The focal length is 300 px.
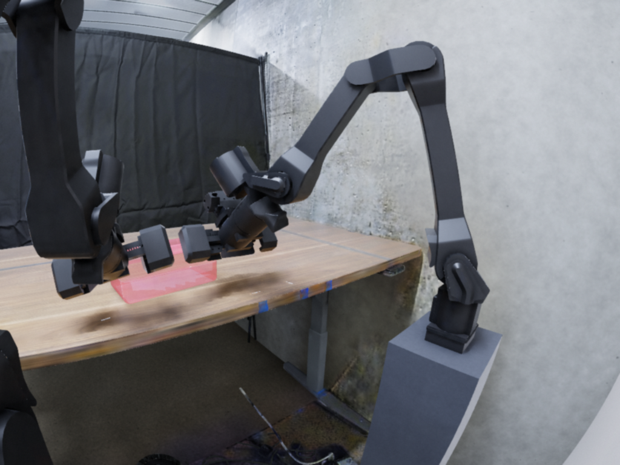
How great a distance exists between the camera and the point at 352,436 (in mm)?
1088

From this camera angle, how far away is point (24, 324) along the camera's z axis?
11.90 inches

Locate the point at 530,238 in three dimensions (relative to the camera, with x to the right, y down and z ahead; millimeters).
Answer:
(614, 16, 668)

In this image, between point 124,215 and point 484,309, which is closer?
point 484,309

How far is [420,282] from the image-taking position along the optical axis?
95.7 centimetres

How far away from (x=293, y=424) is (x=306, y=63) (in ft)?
5.50

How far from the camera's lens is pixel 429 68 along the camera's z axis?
301 mm

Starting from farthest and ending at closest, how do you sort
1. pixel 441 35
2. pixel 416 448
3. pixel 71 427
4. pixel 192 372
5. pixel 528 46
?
pixel 192 372 → pixel 71 427 → pixel 441 35 → pixel 528 46 → pixel 416 448

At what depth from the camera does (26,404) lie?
0.07 m

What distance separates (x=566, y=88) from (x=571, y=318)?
2.069 ft

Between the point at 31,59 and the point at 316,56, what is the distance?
1.31 meters

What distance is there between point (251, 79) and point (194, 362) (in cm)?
161.8

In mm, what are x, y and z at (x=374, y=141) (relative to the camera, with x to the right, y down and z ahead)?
(237, -332, 1040)

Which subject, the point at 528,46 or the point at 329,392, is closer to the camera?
the point at 528,46

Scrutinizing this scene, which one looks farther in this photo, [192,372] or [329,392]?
[192,372]

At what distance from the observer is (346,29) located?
105.5cm

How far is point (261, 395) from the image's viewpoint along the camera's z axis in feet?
4.40

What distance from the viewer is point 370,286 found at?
1.12 metres

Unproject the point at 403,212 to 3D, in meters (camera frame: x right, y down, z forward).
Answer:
(0.321, -0.070, 0.984)

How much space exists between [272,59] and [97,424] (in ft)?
6.78

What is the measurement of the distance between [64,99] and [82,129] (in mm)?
1066

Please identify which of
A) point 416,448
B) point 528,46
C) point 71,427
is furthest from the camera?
point 71,427

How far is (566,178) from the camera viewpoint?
572 mm
